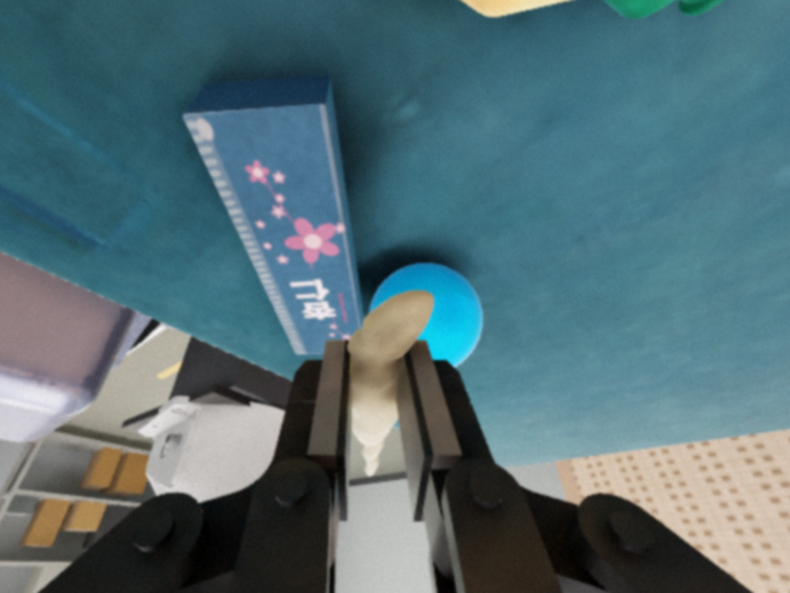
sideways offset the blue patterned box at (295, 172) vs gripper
Left 0.029 m
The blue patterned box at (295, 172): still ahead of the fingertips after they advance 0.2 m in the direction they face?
Nope
